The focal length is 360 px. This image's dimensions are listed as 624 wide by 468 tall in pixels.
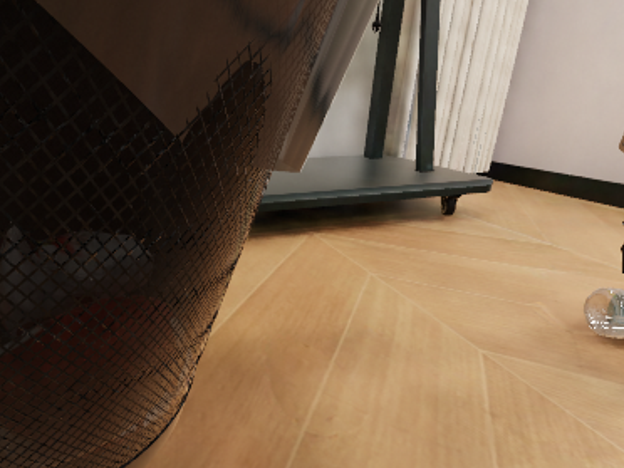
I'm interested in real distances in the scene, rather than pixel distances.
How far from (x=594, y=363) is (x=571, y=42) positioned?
3.462 ft

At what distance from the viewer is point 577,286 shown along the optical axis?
617 millimetres

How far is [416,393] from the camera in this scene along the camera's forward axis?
35.5 cm

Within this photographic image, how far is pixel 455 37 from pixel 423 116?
35.5cm

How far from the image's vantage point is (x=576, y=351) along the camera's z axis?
45.2 centimetres

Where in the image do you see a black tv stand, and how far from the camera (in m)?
[361,175], 0.888 m

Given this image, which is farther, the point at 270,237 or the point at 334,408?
the point at 270,237

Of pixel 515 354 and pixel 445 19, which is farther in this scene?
pixel 445 19

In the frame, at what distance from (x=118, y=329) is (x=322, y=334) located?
35.3 centimetres

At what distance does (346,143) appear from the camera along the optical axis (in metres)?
1.247

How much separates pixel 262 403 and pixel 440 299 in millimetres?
315

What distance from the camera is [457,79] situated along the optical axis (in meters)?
1.200

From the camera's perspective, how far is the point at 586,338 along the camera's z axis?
0.481 meters

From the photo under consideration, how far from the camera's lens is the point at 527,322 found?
50.0 cm

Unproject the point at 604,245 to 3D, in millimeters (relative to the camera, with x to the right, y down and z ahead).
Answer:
(531, 31, 802)

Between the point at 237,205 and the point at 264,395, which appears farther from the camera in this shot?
the point at 264,395

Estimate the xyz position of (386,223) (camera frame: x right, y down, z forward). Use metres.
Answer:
(0.145, -0.016, 0.844)

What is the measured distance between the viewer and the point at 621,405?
1.241 feet
